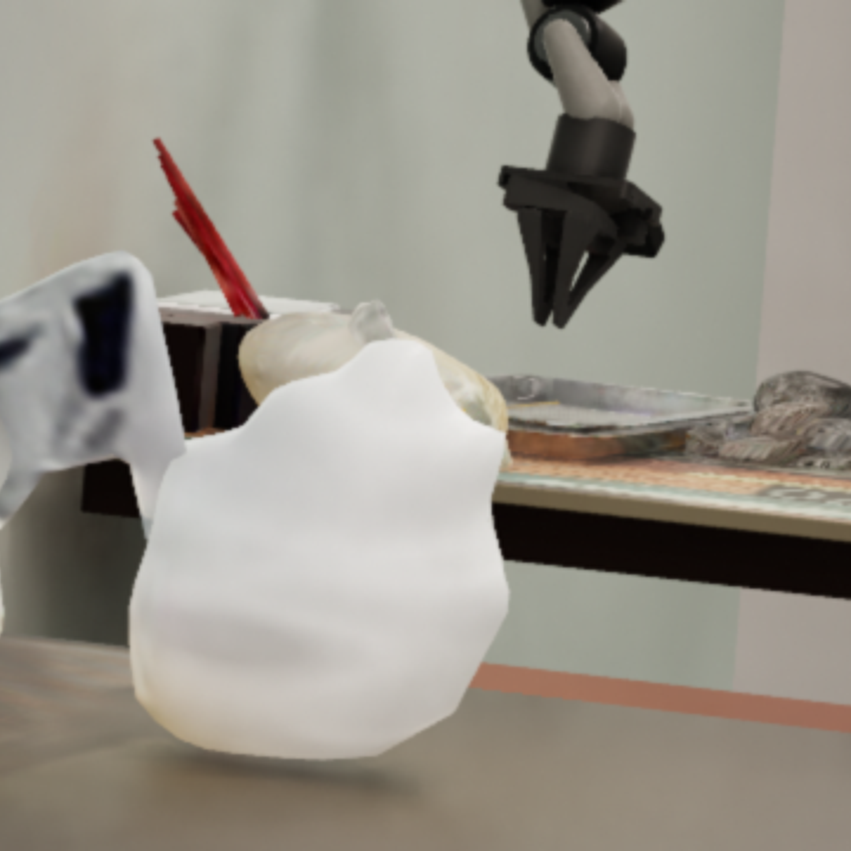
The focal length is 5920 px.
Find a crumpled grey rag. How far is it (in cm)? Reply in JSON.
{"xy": [823, 424], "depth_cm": 397.6}
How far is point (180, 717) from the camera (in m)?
2.472
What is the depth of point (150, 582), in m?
2.463
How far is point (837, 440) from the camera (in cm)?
396.6
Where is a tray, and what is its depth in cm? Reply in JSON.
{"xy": [599, 443], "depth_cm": 387.3}
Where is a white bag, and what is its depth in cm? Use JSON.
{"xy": [322, 561], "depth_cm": 240.8}
